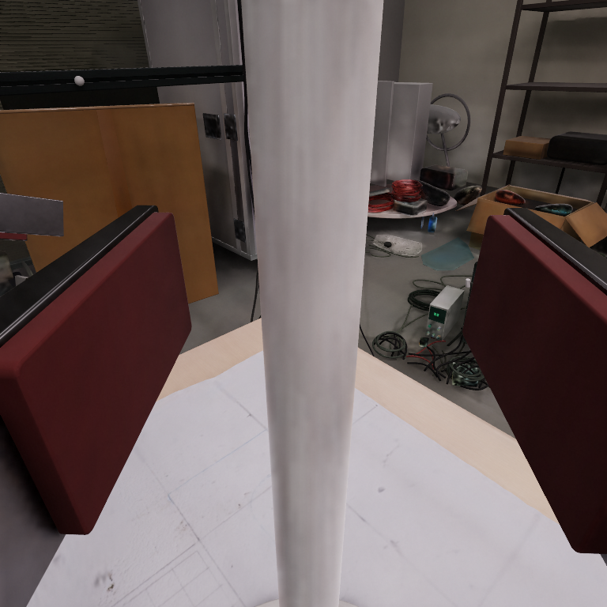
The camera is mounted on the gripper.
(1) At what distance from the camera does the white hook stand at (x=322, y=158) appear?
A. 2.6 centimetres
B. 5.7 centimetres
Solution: B.
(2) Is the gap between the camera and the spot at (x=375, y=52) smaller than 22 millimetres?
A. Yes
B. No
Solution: B.
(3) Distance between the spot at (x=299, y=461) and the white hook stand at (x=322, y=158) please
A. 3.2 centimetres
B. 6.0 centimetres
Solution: B.
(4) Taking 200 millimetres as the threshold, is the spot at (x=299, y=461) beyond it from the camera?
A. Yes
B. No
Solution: B.
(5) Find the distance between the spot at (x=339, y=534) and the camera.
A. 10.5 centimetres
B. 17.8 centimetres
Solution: A.
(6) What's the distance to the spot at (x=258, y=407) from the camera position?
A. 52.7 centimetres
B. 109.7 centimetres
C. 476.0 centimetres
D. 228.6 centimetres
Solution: A.
